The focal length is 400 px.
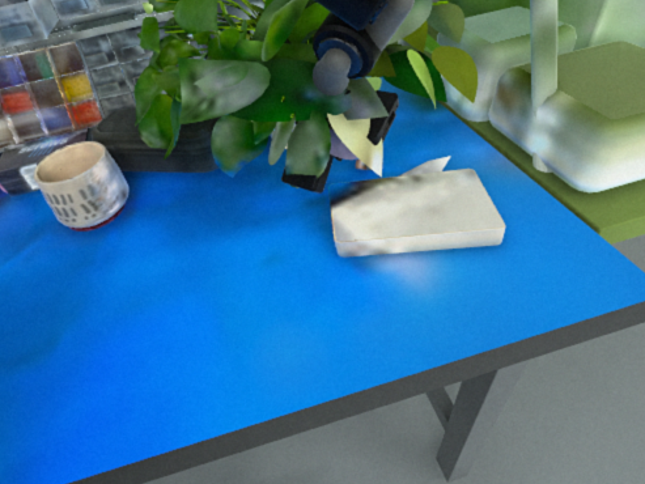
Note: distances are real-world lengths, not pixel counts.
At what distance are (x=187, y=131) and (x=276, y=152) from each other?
0.235 meters

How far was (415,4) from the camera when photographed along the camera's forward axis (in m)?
0.387

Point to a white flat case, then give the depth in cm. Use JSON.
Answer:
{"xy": [437, 203], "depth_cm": 48.4}

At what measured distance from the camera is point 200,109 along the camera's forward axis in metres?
0.328

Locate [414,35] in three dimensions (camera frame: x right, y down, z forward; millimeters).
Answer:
(112, -266, 489)

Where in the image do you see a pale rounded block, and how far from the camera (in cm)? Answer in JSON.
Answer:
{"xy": [602, 117], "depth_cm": 49.5}

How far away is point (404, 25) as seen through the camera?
0.384 metres

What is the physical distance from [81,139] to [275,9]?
424mm

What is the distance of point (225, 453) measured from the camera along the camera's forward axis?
389mm

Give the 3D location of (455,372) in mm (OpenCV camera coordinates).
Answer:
(117, 112, 412)

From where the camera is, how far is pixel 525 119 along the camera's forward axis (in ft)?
1.910

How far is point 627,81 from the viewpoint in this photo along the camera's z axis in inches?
21.28

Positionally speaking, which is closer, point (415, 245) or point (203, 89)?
point (203, 89)

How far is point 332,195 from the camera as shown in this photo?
506 mm

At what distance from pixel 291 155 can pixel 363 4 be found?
0.528 ft

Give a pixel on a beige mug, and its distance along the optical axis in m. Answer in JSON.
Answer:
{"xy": [79, 190], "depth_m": 0.468}

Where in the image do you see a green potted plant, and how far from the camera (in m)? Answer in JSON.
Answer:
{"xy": [287, 26], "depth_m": 0.324}

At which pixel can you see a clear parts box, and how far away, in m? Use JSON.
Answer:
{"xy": [0, 93], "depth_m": 0.538}

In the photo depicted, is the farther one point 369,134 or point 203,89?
point 369,134

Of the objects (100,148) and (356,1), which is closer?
(356,1)

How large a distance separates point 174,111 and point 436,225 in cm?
32.4

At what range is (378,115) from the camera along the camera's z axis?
0.378 m
